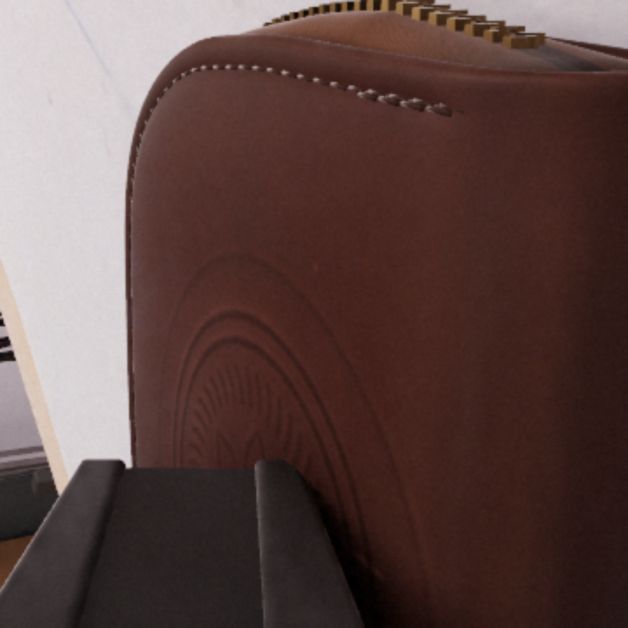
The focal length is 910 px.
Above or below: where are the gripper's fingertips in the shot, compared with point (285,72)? Below
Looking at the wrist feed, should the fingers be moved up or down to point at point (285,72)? Up
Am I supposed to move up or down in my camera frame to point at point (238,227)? Up
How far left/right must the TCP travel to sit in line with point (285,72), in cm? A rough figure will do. Right: 1 cm
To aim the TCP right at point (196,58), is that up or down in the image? Up
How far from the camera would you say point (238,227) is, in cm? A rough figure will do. About 10 cm
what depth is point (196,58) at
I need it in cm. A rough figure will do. About 11 cm
